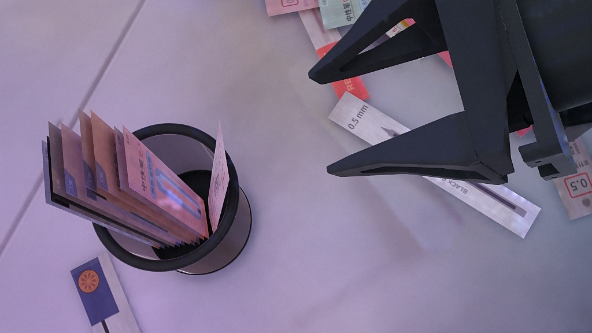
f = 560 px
From the camera's viewpoint, the farther of the apricot pen packet near (159, 177) and the point at (362, 99) is the point at (362, 99).
From the viewpoint of this photo, the point at (195, 261) is 32.6 cm away.
Between the point at (472, 81) and the point at (450, 62), the one closer to the camera is the point at (472, 81).
The camera is separated from the point at (180, 196) by 34.6 cm.
The photo places the point at (178, 185) at a depth of 35.0 cm.
Measured from the camera, the point at (339, 2) is 46.7 cm away.
The apricot pen packet near (159, 177) and the point at (180, 196) sit about 4.1 cm from each other.
